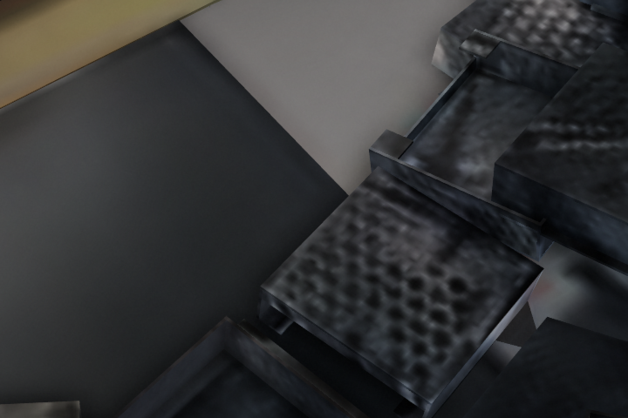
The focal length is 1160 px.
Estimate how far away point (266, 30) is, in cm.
29.3
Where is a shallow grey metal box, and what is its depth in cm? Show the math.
Position in the image: (410, 291)
Edges: (313, 232), (485, 352)
Size in the image = √((485 - 313)² + (352 - 232)²) = 210 px
Real size ≈ 4.3 cm
Distance from the camera = focal length × real size / size in the image = 1160 × 4.3 / 210 = 23.8 cm
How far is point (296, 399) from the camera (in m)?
0.233
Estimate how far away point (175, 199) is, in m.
0.264
